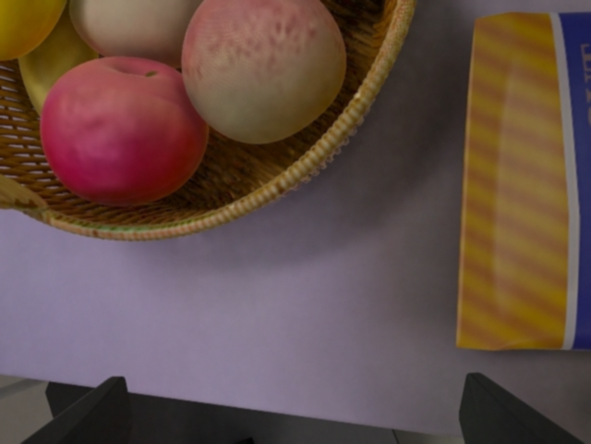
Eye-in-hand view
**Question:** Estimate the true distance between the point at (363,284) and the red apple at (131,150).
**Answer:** 5.6 inches

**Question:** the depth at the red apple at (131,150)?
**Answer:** 8.2 inches

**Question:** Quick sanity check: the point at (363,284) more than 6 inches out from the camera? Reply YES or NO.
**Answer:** YES

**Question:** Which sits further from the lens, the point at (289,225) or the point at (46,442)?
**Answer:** The point at (289,225)

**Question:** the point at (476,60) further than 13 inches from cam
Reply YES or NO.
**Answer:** NO

